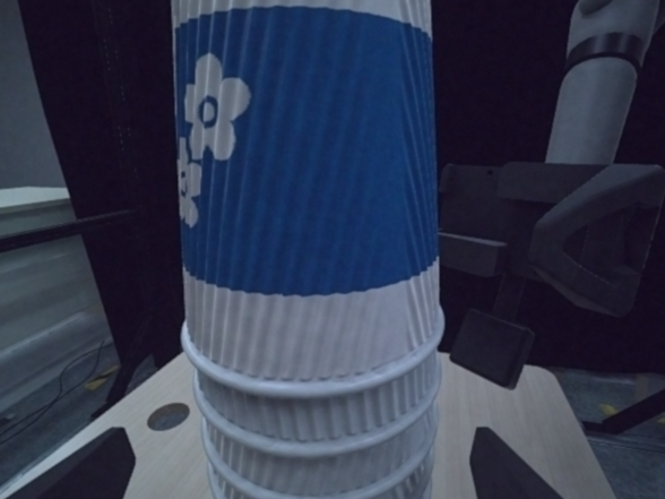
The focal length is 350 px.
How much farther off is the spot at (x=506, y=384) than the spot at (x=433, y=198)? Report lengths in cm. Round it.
The spot at (x=506, y=384) is farther by 13 cm.

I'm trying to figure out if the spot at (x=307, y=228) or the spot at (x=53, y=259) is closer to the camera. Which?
The spot at (x=307, y=228).

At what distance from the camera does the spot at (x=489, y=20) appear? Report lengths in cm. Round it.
Somewhere near 120 cm.

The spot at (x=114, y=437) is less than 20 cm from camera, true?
Yes.

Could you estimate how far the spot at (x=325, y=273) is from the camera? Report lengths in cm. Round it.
The depth is 7 cm.

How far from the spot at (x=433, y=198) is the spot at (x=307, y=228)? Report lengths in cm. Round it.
About 4 cm apart.

